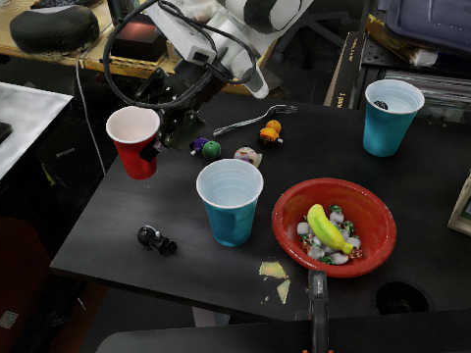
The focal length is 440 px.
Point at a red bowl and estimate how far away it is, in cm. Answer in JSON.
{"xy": [285, 216], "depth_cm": 68.2}
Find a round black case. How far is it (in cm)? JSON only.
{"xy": [43, 36], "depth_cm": 101.9}
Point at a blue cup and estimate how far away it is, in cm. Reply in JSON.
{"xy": [227, 202], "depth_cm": 71.3}
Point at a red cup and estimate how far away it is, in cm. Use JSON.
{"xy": [126, 129], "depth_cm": 67.7}
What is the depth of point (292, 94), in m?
2.168
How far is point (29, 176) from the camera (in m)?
1.110
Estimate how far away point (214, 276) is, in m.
0.660
